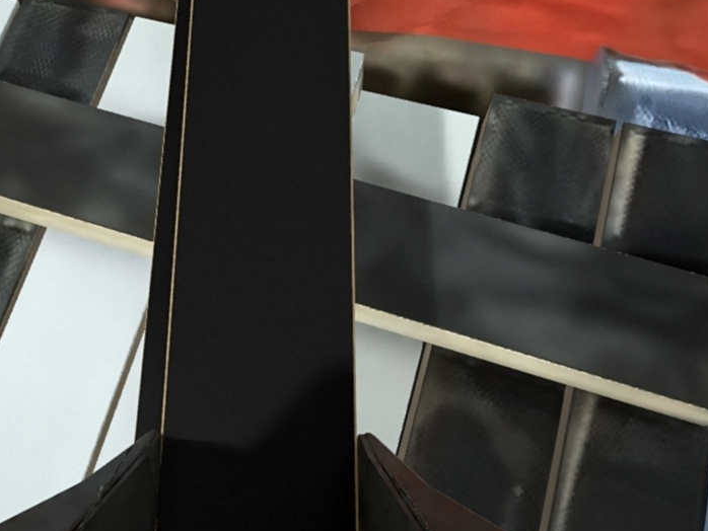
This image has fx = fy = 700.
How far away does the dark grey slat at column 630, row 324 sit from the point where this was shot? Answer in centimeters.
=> The dark grey slat at column 630, row 324 sits about 21.3 cm away.
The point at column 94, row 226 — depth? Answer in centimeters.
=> Estimated at 21.6 cm.
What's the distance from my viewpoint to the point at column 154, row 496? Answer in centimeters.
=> The depth is 13.0 cm.
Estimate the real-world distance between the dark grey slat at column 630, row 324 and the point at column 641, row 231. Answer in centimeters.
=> approx 4.9 cm
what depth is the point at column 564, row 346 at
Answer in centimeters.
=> Depth: 21.0 cm.
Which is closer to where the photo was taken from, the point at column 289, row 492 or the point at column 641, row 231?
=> The point at column 289, row 492, I think.
